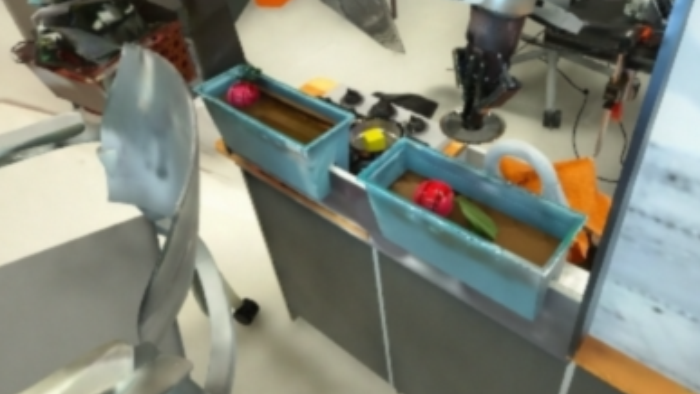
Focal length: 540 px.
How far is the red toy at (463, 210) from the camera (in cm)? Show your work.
True size ≈ 10.7 cm
Endpoints: (418, 187), (497, 228)
Size in pixels = √((497 − 418)² + (228 − 187)²) = 89 px
Depth = focal length × true size / size in pixels = 540 × 10.7 / 89 = 64.9 cm
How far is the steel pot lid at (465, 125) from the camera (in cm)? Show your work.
True size ≈ 9.9 cm
Endpoints: (439, 122), (504, 130)
Size in pixels = √((504 − 439)² + (130 − 122)²) = 65 px
Depth = focal length × true size / size in pixels = 540 × 9.9 / 65 = 82.2 cm
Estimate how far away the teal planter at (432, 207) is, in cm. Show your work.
True size ≈ 26.7 cm
Endpoints: (358, 173), (562, 269)
Size in pixels = √((562 − 358)² + (269 − 173)²) = 225 px
Depth = focal length × true size / size in pixels = 540 × 26.7 / 225 = 64.1 cm
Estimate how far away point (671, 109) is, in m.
0.440
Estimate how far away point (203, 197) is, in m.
1.763
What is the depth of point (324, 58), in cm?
239.1
